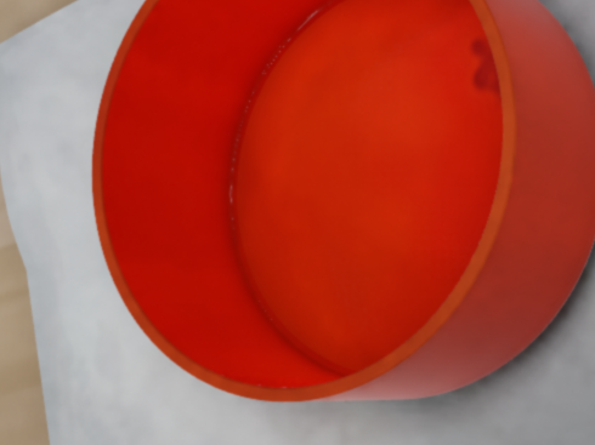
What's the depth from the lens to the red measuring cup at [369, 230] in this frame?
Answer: It's roughly 0.304 meters from the lens.
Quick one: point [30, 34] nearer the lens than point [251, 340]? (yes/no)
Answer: no
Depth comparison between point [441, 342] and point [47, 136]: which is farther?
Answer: Point [47, 136], I'd say.
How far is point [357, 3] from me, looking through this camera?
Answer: 0.310 meters from the camera.
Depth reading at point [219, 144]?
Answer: It's 0.317 meters away.
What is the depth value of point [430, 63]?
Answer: 0.301 meters.
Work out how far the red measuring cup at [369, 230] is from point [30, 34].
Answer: About 0.083 meters.
